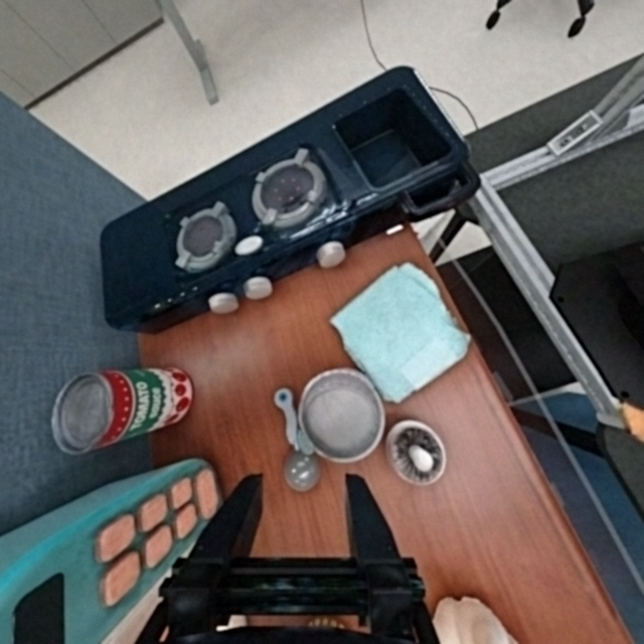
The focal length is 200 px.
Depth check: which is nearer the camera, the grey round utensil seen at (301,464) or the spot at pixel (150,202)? From the camera's viewpoint, the closer of the grey round utensil seen at (301,464) and the spot at pixel (150,202) is the grey round utensil seen at (301,464).
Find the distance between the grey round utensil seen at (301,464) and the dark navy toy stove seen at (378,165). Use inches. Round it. From the grey round utensil seen at (301,464) to the dark navy toy stove seen at (378,165) it is 13 in.
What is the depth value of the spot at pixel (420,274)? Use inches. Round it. Looking through the camera, the spot at pixel (420,274) is about 8 in away.
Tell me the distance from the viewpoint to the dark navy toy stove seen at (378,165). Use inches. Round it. From where the picture was taken, the dark navy toy stove seen at (378,165) is about 9 in away.
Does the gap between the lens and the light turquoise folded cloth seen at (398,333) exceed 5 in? yes
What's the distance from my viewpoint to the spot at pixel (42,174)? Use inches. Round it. The camera sees the spot at pixel (42,174) at a depth of 10 in.
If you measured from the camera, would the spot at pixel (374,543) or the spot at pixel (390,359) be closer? Of the two, the spot at pixel (374,543) and the spot at pixel (390,359), the one nearest the camera is the spot at pixel (374,543).
